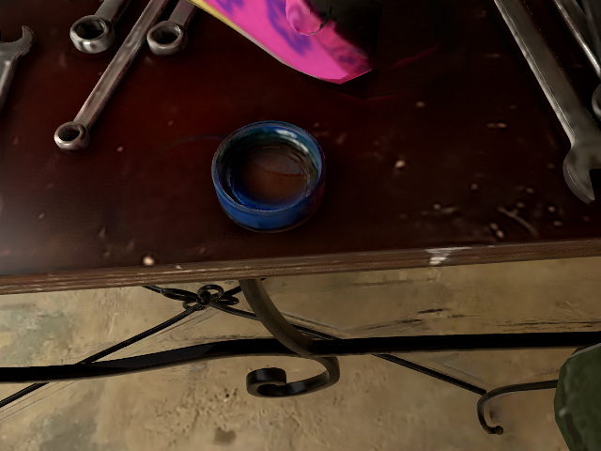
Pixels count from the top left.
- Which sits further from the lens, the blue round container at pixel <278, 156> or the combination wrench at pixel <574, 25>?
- The combination wrench.
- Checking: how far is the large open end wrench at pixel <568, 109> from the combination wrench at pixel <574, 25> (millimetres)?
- 53 mm.
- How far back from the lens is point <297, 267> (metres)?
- 0.203 m.
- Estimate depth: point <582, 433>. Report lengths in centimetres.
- 7.2 cm.
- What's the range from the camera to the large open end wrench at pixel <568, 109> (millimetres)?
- 222 mm.
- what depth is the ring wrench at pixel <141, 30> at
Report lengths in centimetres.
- 24.8 cm.
